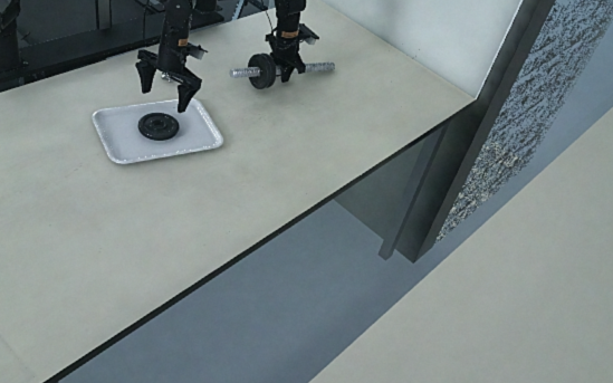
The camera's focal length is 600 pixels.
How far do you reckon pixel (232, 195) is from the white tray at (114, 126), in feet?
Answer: 1.1 ft
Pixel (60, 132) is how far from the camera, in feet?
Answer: 4.5 ft
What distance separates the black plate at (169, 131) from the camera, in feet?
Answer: 4.7 ft
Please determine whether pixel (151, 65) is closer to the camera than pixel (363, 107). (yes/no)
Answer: yes
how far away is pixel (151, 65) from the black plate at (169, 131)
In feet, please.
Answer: 0.5 ft
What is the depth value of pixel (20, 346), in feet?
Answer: 3.2 ft
